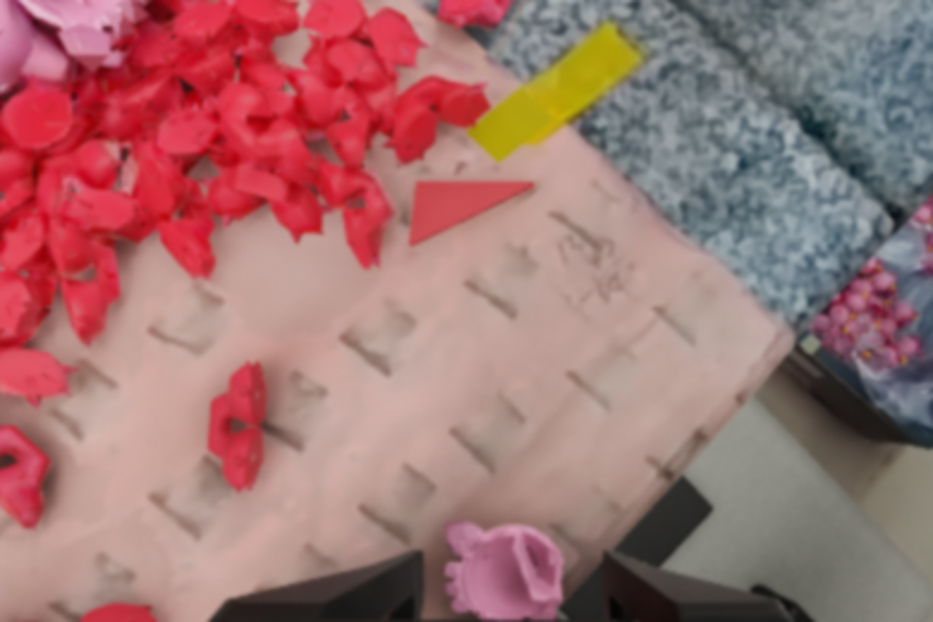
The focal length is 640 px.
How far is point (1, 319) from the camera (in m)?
0.162
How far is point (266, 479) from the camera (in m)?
0.179
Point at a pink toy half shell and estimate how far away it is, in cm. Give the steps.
Location: (503, 556)
Edges: (445, 569), (562, 574)
Size in pixels = sqrt((562 - 445)^2 + (574 - 569)^2) = 117 px
Actual size ≈ 3.2 cm
Depth = focal length * actual size / size in pixels = 640 * 3.2 / 117 = 17.5 cm
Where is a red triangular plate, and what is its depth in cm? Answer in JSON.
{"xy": [434, 211], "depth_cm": 18.9}
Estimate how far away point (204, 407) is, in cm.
17.9
